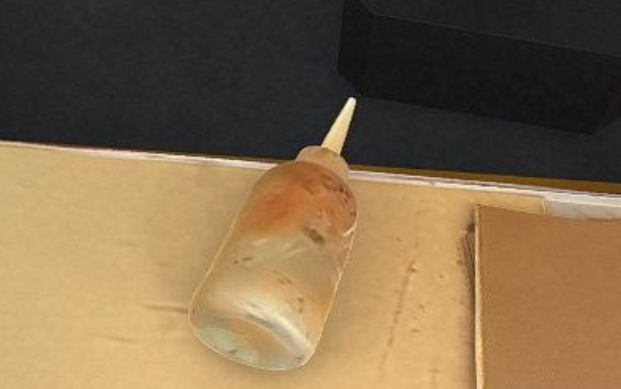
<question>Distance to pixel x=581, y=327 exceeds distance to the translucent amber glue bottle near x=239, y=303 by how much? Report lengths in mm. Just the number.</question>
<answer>59</answer>
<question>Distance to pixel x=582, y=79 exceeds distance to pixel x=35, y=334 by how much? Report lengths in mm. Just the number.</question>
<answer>944</answer>
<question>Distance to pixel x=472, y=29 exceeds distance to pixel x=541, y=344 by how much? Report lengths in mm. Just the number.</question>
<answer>911</answer>
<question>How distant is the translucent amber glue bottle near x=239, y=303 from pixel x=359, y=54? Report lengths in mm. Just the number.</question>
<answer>1130</answer>
